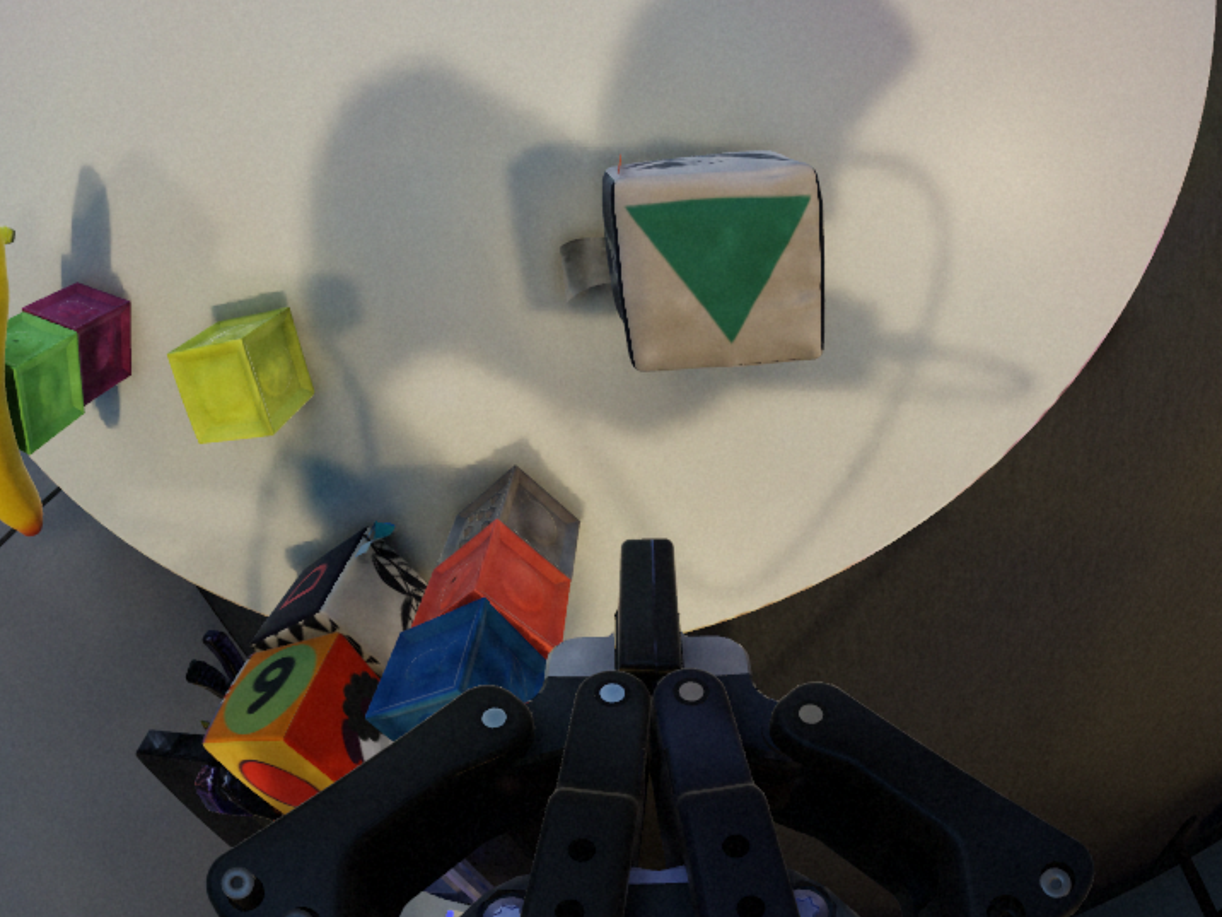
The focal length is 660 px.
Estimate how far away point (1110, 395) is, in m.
1.151
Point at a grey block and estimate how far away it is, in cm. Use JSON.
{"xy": [553, 538], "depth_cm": 35.2}
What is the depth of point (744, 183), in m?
0.226
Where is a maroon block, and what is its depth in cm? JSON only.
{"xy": [98, 332], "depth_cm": 30.2}
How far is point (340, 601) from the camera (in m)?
0.329
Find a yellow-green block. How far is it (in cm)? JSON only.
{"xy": [234, 361], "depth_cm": 29.0}
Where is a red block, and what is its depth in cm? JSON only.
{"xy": [487, 559], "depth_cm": 28.9}
